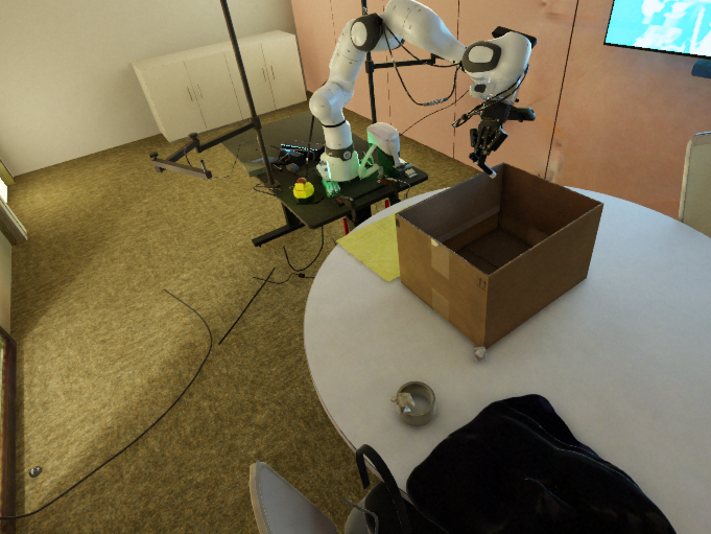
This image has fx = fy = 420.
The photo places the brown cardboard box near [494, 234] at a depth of 1.50 metres.
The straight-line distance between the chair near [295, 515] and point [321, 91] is 1.34 metres.
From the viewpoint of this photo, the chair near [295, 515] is 0.83 metres away.
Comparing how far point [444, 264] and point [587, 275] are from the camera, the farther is point [587, 275].
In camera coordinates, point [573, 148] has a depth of 2.54 metres.
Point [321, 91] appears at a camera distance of 1.56 metres.
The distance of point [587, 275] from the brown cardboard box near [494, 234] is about 0.34 metres.
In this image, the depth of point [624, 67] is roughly 2.10 metres.
